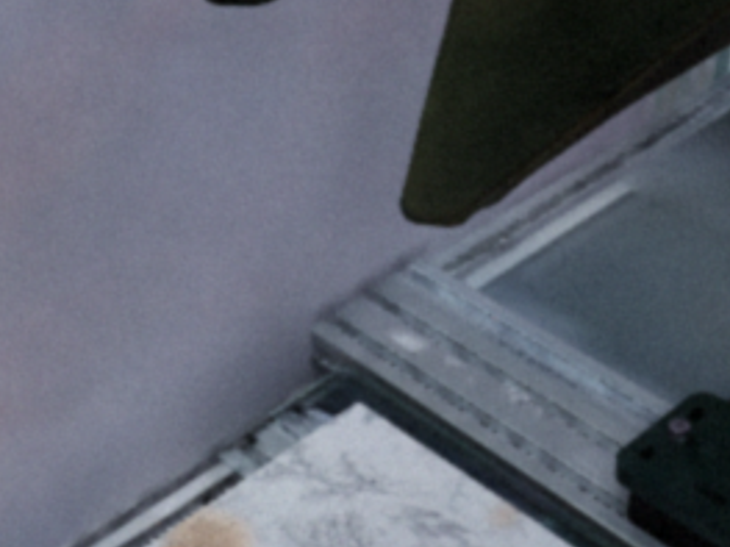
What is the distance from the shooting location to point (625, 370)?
31.68 inches

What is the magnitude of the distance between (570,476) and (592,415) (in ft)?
0.127

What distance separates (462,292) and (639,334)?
9.9 cm

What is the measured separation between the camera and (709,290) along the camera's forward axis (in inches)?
33.71

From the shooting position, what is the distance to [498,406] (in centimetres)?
78.3

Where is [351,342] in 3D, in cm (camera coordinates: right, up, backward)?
(-0.8, -3.8, -82.4)

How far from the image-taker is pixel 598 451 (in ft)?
2.483

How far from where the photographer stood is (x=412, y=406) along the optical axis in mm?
793

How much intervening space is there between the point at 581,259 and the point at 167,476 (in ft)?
0.882

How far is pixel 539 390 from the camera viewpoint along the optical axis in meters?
0.792

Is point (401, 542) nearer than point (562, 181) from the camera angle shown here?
Yes

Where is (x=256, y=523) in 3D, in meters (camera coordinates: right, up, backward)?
(-0.051, -0.119, -0.716)

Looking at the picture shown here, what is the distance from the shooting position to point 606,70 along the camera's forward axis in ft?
0.945

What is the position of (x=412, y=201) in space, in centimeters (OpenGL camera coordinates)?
(0.9, 1.4, -29.3)

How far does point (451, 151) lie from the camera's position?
29.3 cm

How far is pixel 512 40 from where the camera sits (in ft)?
0.977

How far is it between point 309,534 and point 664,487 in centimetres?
16.3

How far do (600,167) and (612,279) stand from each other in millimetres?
117

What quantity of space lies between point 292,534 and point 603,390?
0.193 meters
